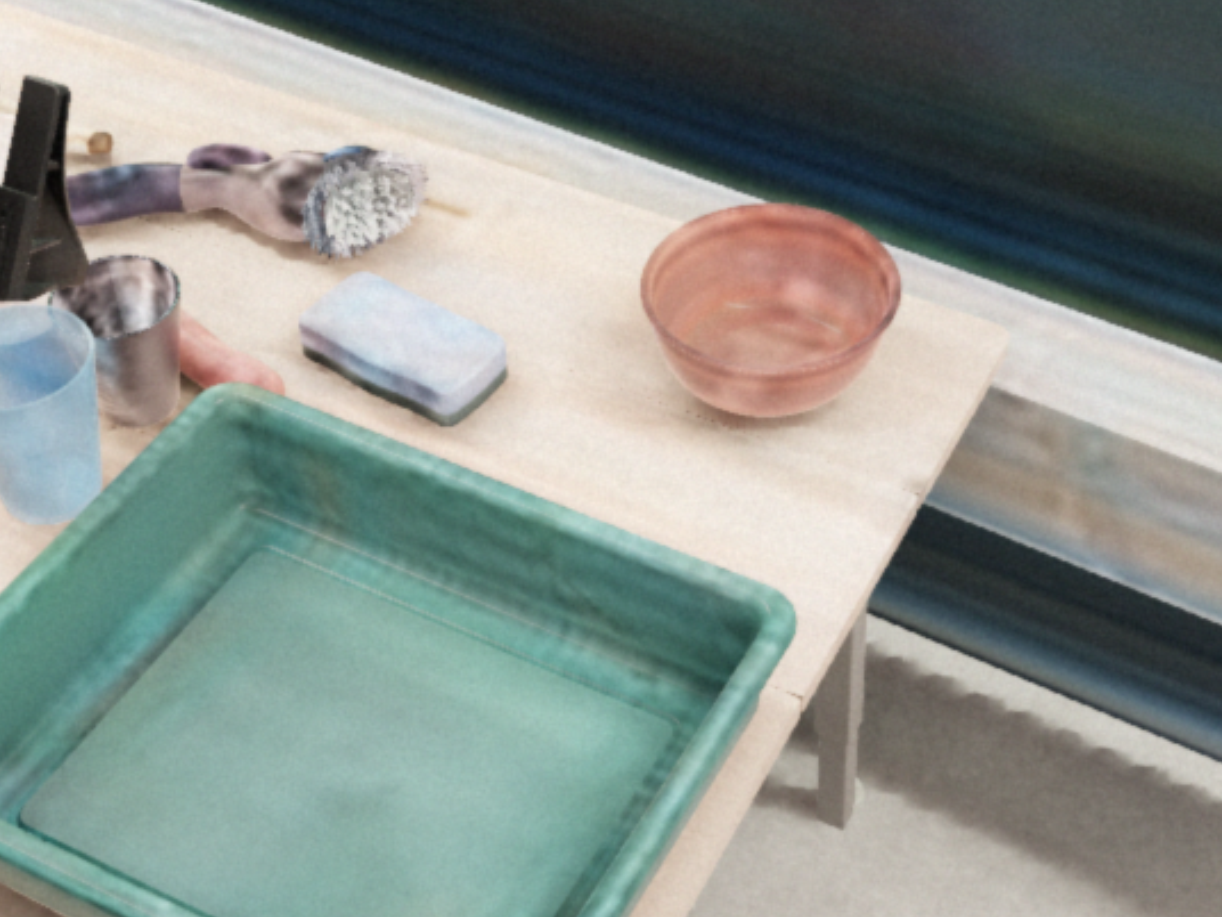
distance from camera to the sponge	115 centimetres.
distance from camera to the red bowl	119 centimetres.
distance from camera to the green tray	100 centimetres.
